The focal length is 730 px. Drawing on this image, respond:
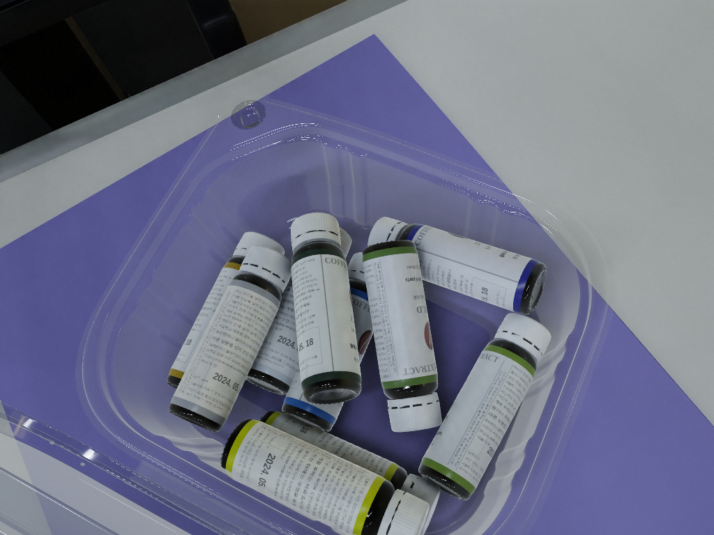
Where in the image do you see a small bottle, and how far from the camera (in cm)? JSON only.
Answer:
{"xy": [215, 377], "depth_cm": 28.8}

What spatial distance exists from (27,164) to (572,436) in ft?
1.040

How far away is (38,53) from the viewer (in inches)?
26.03

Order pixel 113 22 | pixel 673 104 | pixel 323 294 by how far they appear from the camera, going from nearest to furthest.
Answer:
1. pixel 323 294
2. pixel 673 104
3. pixel 113 22

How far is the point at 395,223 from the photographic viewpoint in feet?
1.075

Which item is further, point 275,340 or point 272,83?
point 272,83

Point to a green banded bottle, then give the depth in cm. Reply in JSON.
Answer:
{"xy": [454, 466], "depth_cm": 27.8}

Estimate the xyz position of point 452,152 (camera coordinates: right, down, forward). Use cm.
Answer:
(4.8, -5.8, 36.7)

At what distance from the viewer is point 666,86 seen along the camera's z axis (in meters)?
0.368

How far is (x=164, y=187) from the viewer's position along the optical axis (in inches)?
14.98

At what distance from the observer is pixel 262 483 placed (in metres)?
0.267

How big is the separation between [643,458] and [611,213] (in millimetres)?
114

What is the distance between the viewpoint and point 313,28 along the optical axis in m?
0.421

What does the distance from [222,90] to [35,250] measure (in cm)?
13.1

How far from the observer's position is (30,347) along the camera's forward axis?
13.86 inches

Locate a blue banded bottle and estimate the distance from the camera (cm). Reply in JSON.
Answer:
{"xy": [464, 265], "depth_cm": 30.6}

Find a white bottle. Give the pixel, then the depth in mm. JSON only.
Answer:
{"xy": [330, 485], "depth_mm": 260}

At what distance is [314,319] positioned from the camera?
286 millimetres

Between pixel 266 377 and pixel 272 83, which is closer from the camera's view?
pixel 266 377

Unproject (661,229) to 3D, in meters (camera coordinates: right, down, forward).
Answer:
(0.141, -0.018, 0.337)

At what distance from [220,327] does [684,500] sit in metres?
0.197
